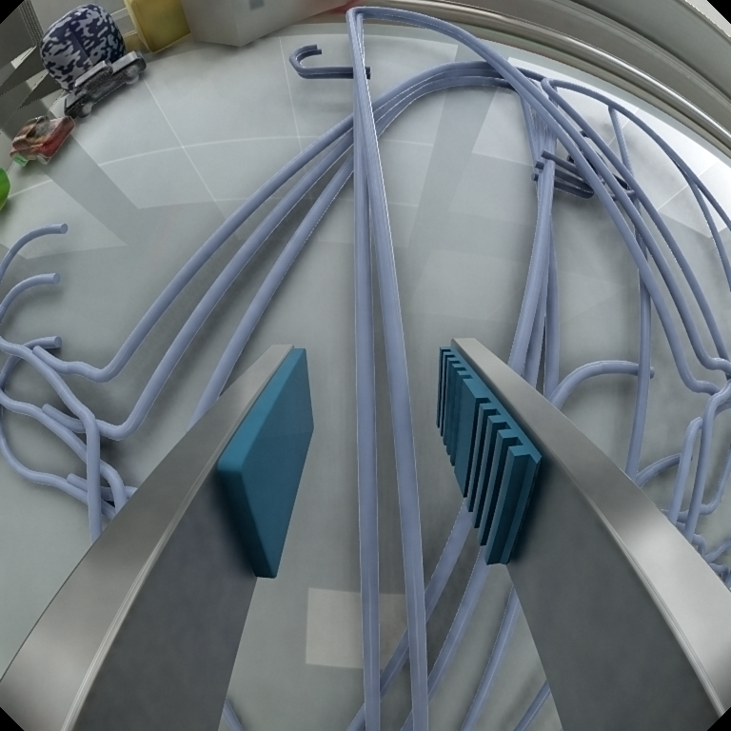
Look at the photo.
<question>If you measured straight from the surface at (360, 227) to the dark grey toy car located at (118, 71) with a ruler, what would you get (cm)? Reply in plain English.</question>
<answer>Close to 21.4 cm.</answer>
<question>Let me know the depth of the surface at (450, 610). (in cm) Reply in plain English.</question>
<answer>The camera is 9.2 cm from the surface at (450, 610).</answer>
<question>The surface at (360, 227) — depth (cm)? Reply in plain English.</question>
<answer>9.6 cm or so.</answer>
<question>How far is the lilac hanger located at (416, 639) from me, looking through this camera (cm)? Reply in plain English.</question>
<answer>Roughly 7.2 cm from the viewpoint.</answer>
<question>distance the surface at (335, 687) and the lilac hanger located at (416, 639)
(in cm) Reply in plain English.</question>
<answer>About 5.1 cm.</answer>
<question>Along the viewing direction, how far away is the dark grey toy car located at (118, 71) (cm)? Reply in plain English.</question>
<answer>That's 11.9 cm.</answer>
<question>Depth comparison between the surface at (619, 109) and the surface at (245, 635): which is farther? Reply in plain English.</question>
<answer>I think the surface at (619, 109).</answer>
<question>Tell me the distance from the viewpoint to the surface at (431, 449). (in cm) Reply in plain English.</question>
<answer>I'd say 10.1 cm.</answer>
